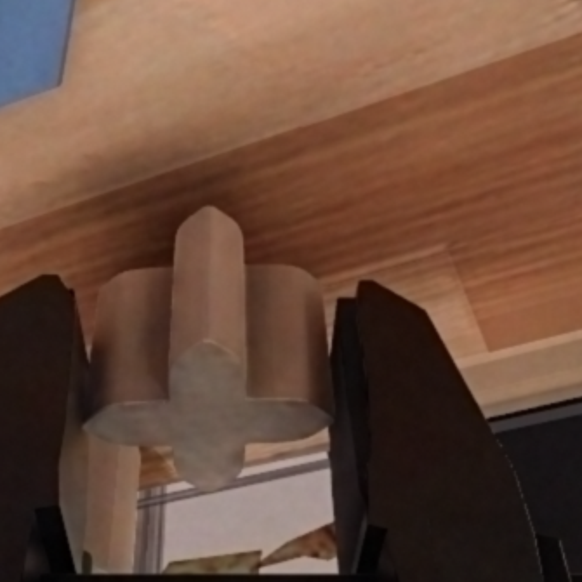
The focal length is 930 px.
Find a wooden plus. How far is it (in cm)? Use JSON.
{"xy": [204, 341], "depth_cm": 11.0}
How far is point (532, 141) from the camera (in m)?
0.13
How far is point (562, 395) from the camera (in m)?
0.17
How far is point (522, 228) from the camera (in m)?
0.14
